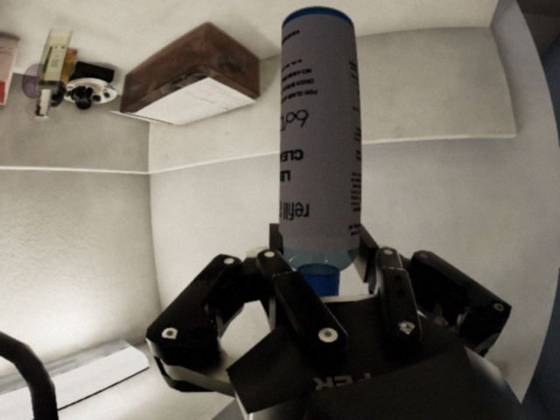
Q: How far must the end effector travel sideways and vertically to aim directly at the clear tall perfume bottle located at column 52, row 73? I need it in cm. No need to be exact. Spell it out.
A: twenty-eight centimetres to the left; fifteen centimetres up
Q: From where the fingers are now, what move reaches the black hair ties? Give all three directions. I need it in cm. No need to be exact. Spell it out.
A: thirty-one centimetres to the left; fourteen centimetres up; twenty centimetres forward
Q: Is the gripper going to be short of the clear tall perfume bottle located at column 52, row 73 even after moving 4 centimetres in the direction it points?
A: yes
